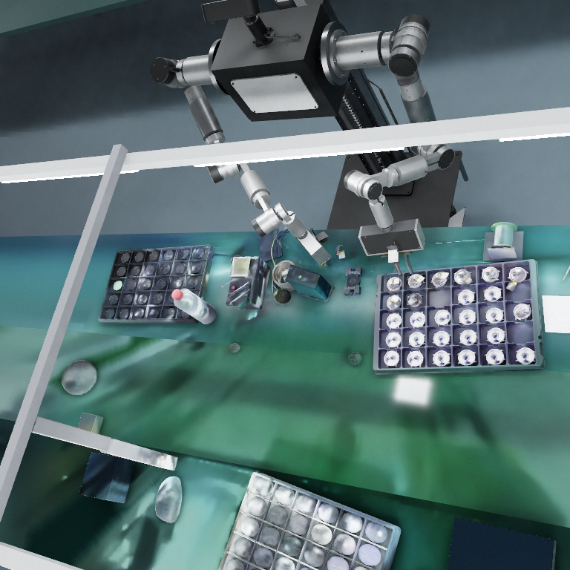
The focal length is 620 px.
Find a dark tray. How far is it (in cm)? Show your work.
Pixel: (515, 335)
Edge pixels: (374, 319), (541, 314)
Size in the image = √((541 − 374)² + (319 − 314)²) = 167 px
Real size ≈ 45.0 cm
Depth = focal length × real size / size in the image = 620 × 45.0 / 167 = 167.1 cm
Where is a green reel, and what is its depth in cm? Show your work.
Pixel: (504, 240)
Edge pixels: (484, 240), (523, 243)
Size in the image = √((523 − 484)² + (243 − 240)²) = 39 px
Real size ≈ 10.5 cm
Depth = focal length × real size / size in the image = 620 × 10.5 / 39 = 166.9 cm
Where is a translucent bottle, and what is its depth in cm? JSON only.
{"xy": [188, 303], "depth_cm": 198.5}
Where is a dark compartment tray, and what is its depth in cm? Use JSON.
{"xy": [142, 286], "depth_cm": 230.6}
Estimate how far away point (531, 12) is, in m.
2.969
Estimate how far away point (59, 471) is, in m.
2.153
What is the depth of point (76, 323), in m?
2.407
